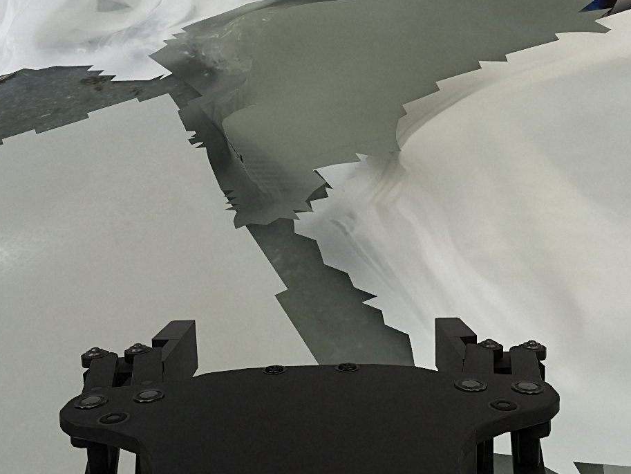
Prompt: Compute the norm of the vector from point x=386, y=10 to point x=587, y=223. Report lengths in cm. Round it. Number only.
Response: 25

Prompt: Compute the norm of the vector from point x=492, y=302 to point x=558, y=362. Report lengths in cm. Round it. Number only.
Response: 5

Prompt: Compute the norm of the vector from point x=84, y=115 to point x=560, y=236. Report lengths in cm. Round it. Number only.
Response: 47

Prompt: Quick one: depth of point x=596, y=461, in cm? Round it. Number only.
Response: 30

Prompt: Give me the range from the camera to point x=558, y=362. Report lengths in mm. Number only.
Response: 328

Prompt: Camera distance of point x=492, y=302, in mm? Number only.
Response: 348

